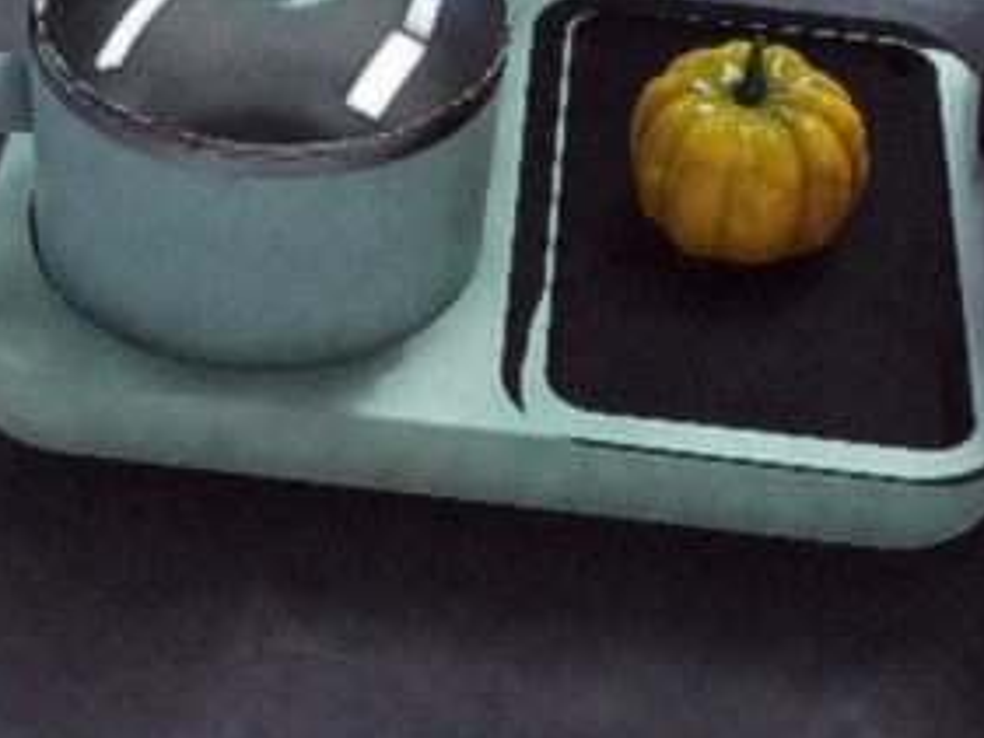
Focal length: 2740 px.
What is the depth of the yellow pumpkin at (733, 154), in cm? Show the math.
True span ≈ 8.2 cm
Edges: (634, 177), (864, 126)
Span in the image = √((864 - 634)² + (177 - 126)²) = 236 px
Distance = focal length × true span / span in the image = 2740 × 8.2 / 236 = 95.2 cm
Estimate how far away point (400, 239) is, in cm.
87.6
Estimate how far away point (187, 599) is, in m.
0.88
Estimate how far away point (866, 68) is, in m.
1.07
